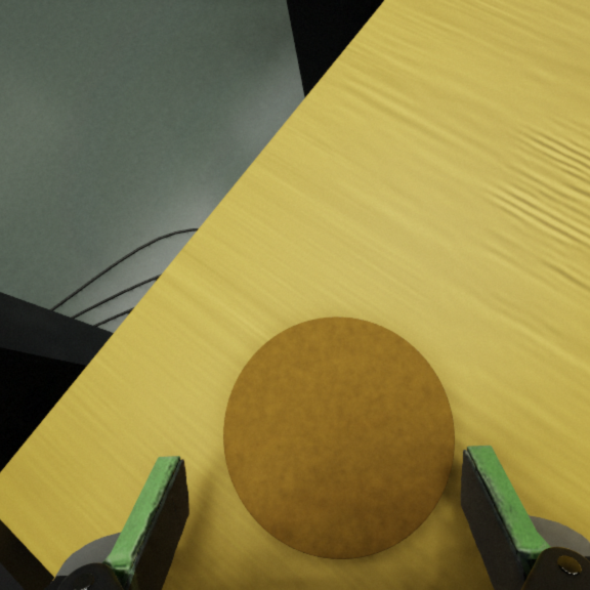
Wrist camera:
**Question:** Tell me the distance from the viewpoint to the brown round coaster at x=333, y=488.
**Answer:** 16.5 centimetres.

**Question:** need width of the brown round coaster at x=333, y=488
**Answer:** 8.8 centimetres.

